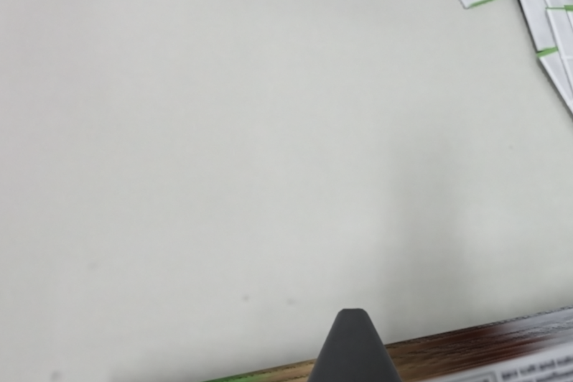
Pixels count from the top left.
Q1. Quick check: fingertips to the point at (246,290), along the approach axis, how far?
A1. 0.074 metres.

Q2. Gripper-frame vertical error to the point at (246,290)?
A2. Down by 0.055 metres.

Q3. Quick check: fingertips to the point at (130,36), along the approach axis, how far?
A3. 0.140 metres.

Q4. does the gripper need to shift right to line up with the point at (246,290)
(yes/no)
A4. No.

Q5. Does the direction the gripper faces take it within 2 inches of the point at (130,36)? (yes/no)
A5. No.

